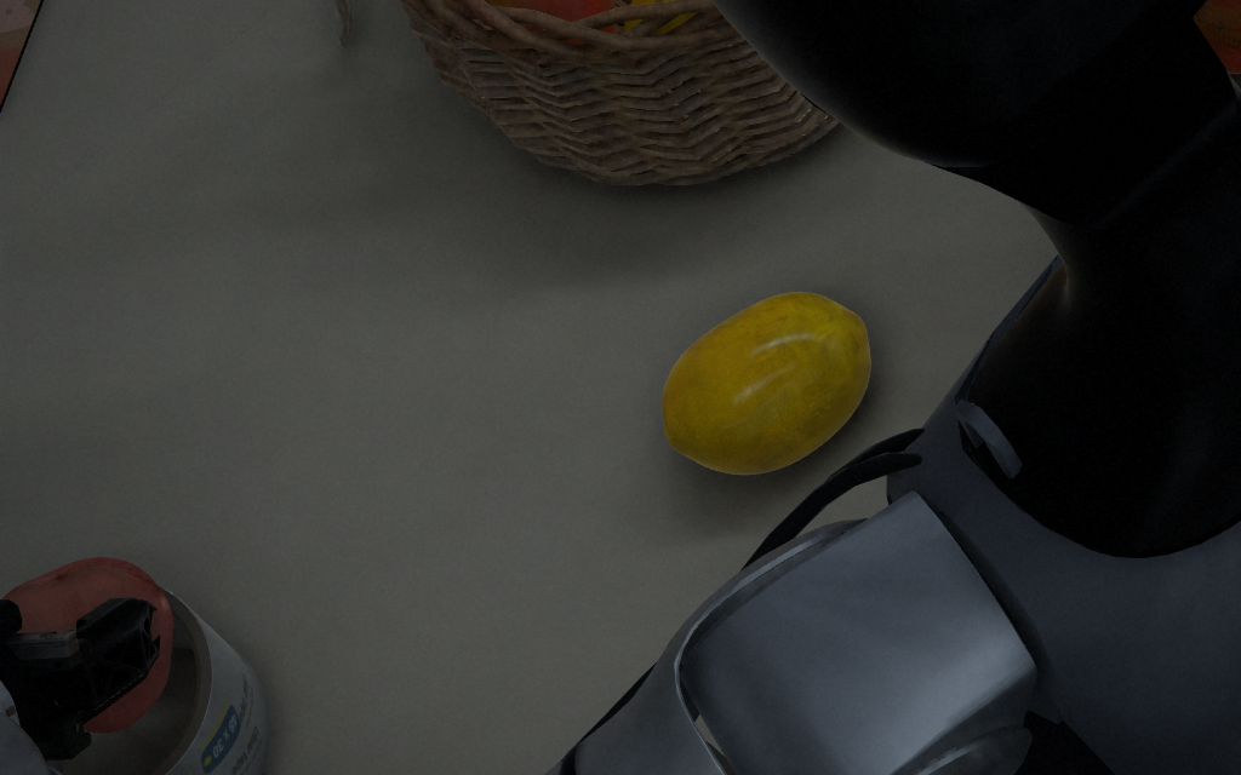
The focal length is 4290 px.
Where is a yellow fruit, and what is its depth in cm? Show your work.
Position in the image: (754, 372)
Endpoints: (674, 448), (863, 322)
Size in the image = sqrt((863 - 674)**2 + (448 - 322)**2) = 227 px
Real size ~ 7.6 cm
Depth = focal length * real size / size in the image = 4290 * 7.6 / 227 = 143.6 cm
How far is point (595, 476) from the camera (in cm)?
148.0
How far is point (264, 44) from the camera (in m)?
1.614
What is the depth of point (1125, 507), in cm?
104.4
